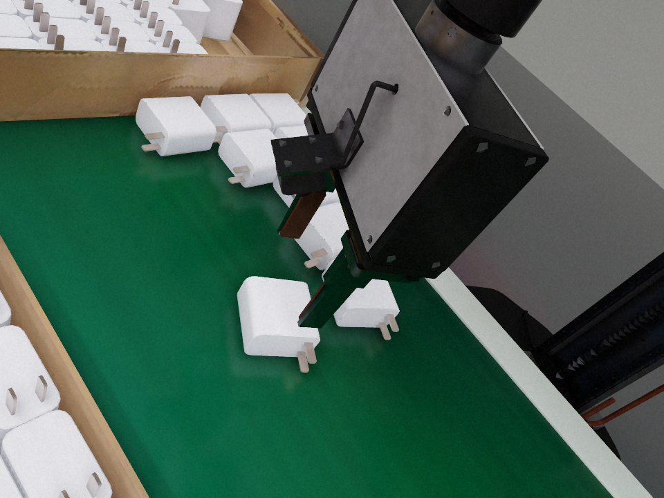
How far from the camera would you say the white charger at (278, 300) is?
0.382 meters
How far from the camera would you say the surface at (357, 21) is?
0.288 meters
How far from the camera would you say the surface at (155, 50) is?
0.474 meters
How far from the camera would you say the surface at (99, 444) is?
0.247 meters
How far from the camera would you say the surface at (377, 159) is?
0.252 meters
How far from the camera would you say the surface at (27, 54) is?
0.380 meters
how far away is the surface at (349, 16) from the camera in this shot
0.296 meters
